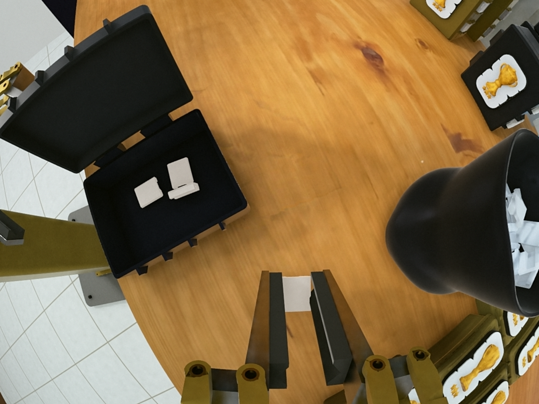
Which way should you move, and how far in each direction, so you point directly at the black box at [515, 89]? Correction is 25.8cm to the right and 16.6cm up.
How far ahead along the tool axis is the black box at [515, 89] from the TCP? I'd say 6.3cm.
